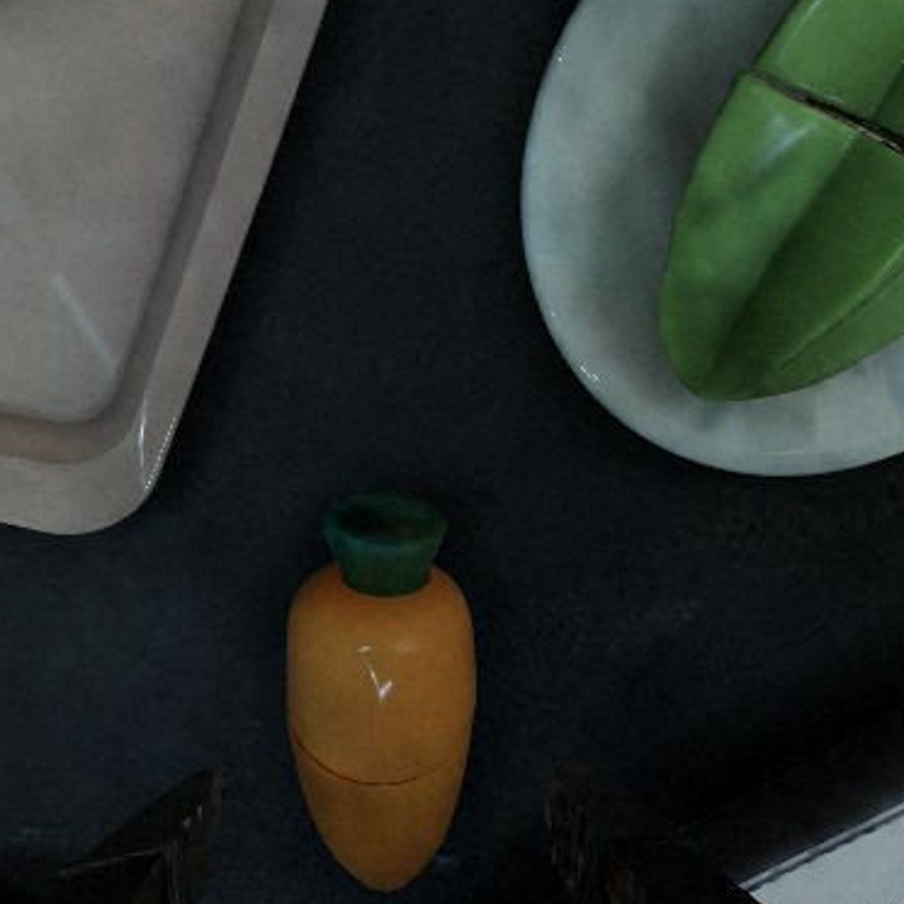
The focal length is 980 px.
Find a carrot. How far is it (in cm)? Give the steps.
Position in the image: (394, 803)
Endpoints: (287, 691), (476, 691)
Apparent size = 476 - 287 = 189 px
Actual size ≈ 3.4 cm
Distance from the camera = focal length × actual size / apparent size = 980 × 3.4 / 189 = 17.6 cm
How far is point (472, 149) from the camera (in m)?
0.165
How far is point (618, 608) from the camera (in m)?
0.198
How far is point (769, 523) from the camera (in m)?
0.191
